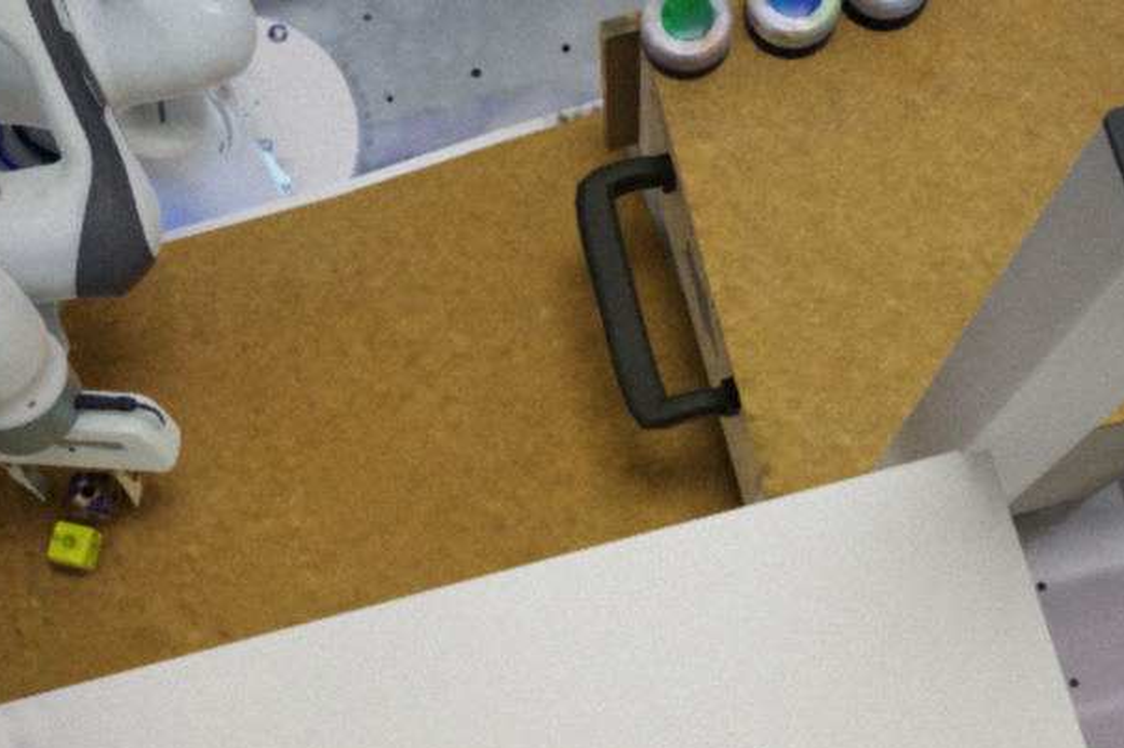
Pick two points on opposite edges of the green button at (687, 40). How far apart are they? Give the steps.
Actual size ≈ 6.8 cm
Edges: (640, 40), (730, 40)
Size in pixels = 730 - 640 = 90 px
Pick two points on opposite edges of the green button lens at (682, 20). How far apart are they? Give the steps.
Actual size ≈ 4.0 cm
Edges: (660, 20), (714, 20)
Size in pixels = 714 - 660 = 54 px
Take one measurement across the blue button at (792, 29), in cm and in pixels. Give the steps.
Actual size ≈ 6.7 cm
Edges: (746, 29), (835, 29)
Size in pixels = 835 - 746 = 89 px
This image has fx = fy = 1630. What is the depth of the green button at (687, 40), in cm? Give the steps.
Distance from the camera = focal length * actual size / size in pixels = 1630 * 6.8 / 90 = 123.2 cm
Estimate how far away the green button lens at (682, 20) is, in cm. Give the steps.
Distance from the camera = focal length * actual size / size in pixels = 1630 * 4.0 / 54 = 120.7 cm
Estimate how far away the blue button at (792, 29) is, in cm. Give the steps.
Distance from the camera = focal length * actual size / size in pixels = 1630 * 6.7 / 89 = 122.7 cm
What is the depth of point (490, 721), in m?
0.75
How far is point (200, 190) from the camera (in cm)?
153.5
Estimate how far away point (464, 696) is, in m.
0.75
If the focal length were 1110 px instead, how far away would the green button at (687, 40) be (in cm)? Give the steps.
Distance from the camera = focal length * actual size / size in pixels = 1110 * 6.8 / 90 = 83.9 cm
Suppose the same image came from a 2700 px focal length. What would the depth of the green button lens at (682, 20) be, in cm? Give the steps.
Distance from the camera = focal length * actual size / size in pixels = 2700 * 4.0 / 54 = 200.0 cm
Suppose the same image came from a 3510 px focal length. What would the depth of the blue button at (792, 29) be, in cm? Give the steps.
Distance from the camera = focal length * actual size / size in pixels = 3510 * 6.7 / 89 = 264.2 cm
